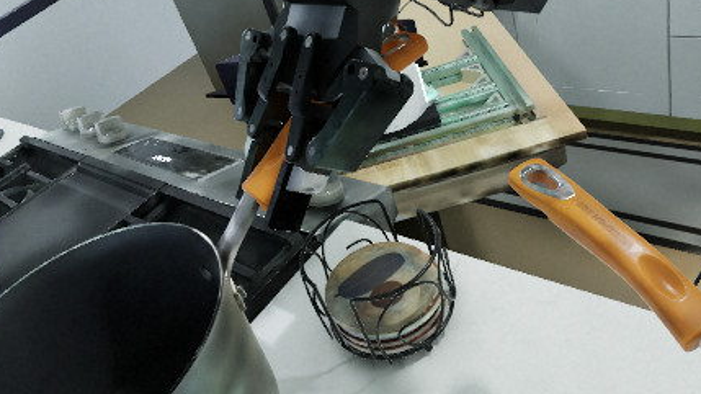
Tell me the distance from the camera to the wire coaster holder near column 399, row 291.
[1] 0.78 m [2] 0.27 m [3] 0.46 m [4] 0.16 m

3

4 m: is the spot at pixel column 507, row 200 farther than that from the camera?
[1] Yes [2] No

2

The spot at pixel column 35, row 165: less than 0.7 m from camera?
[1] No [2] Yes

1

Okay, the spot at pixel column 631, row 295 versus the spot at pixel column 285, row 64: which one's closer to the camera?
[1] the spot at pixel column 631, row 295 [2] the spot at pixel column 285, row 64

2

Tell me the distance from the camera to the spot at pixel column 214, row 188.
[1] 0.80 m [2] 0.34 m [3] 0.52 m

1

In this picture, how far from the camera is the spot at pixel column 325, row 175?
[1] 0.57 m [2] 0.32 m [3] 0.18 m

2

What's the length of the vector from the spot at pixel column 35, row 165 to the wire coaster holder near column 399, row 291?
[1] 1.35 m [2] 0.88 m

2

